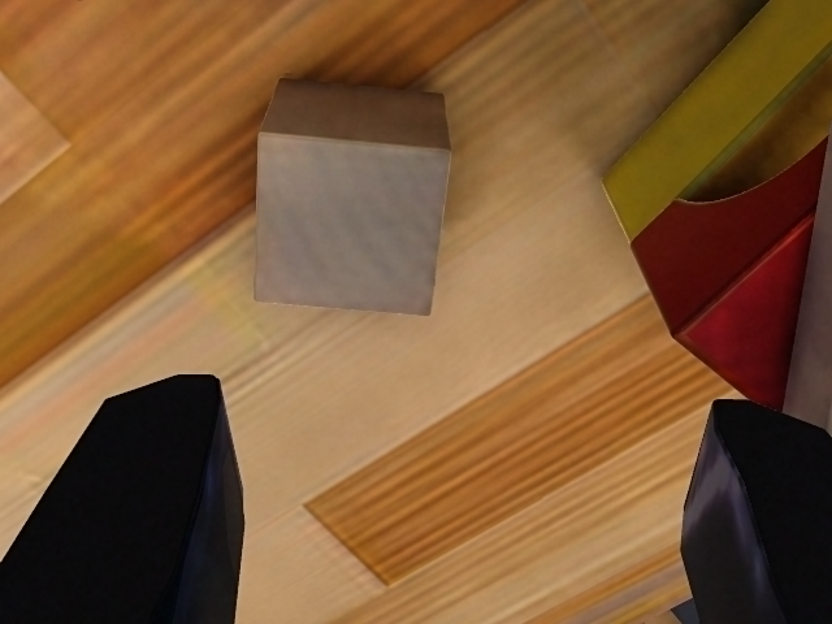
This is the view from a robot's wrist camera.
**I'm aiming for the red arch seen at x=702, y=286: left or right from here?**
right

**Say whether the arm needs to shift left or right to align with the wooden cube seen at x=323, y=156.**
left

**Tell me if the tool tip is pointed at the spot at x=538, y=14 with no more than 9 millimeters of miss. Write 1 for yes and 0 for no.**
0

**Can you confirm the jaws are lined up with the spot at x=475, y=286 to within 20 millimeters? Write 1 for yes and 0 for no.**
0

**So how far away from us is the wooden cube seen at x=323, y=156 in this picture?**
150 millimeters

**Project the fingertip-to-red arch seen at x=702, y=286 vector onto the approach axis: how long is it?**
29 millimeters

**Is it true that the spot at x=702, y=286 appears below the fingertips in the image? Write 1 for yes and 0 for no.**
0

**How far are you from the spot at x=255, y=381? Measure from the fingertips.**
102 millimeters

